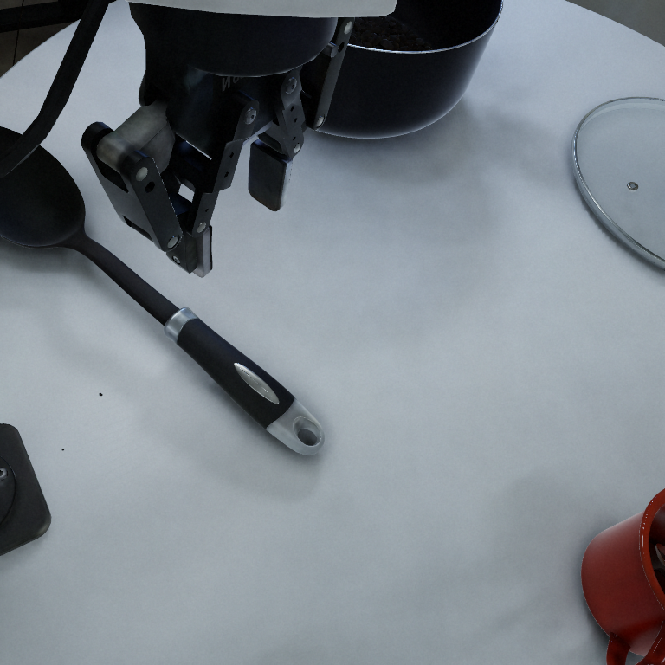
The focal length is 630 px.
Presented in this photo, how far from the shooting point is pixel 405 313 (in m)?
0.493

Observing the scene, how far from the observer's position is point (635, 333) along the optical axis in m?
0.524

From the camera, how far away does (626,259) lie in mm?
567

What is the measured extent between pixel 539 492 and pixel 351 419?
138 millimetres

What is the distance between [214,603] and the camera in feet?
1.197

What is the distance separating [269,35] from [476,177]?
1.371ft

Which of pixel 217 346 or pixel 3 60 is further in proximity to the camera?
pixel 3 60

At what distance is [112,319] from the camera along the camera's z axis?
44.6 cm

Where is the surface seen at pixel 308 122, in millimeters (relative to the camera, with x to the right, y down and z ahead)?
(-12, -104, 314)

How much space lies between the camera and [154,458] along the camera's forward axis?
0.401 metres

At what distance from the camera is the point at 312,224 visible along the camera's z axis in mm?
523

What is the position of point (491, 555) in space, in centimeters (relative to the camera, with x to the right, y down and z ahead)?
(10.2, 14.3, 40.8)

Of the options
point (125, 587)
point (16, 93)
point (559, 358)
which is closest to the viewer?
point (125, 587)

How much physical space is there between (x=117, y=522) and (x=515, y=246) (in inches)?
15.12

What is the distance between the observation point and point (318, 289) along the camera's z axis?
1.608 feet

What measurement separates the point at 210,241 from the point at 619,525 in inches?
11.91

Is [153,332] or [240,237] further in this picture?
[240,237]

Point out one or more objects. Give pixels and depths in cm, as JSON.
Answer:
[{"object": "dark ladle", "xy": [41, 203], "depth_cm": 47.9}]
